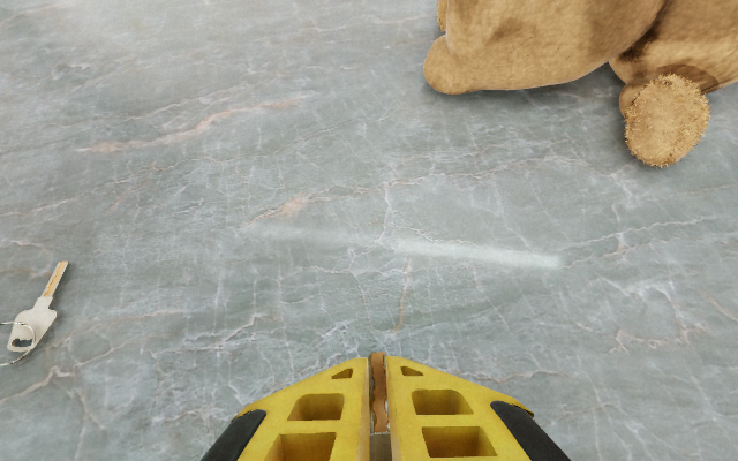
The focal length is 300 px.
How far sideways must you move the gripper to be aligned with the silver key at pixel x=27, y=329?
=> Left by 19.2 centimeters.
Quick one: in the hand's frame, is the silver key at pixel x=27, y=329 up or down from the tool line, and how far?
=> Down by 3.7 centimeters.
